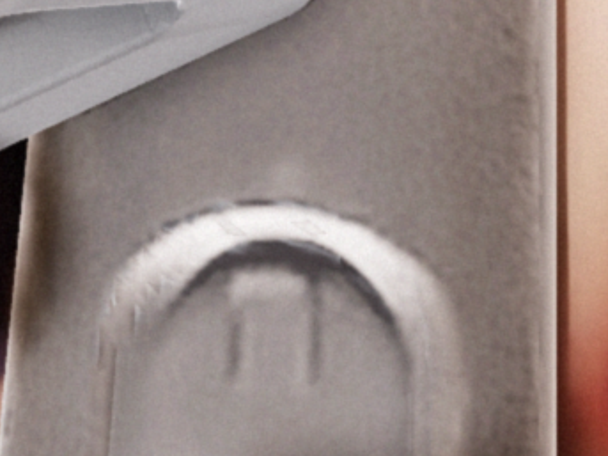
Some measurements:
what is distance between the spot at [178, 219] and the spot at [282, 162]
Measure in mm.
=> About 9 mm.
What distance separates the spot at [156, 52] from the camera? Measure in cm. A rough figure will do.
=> About 14 cm.
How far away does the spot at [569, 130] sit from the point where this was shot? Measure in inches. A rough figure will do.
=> About 7 in.
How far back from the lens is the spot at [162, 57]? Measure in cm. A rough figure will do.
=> About 14 cm.
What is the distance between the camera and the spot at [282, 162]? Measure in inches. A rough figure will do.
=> About 6 in.
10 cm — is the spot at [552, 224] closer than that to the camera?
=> No.
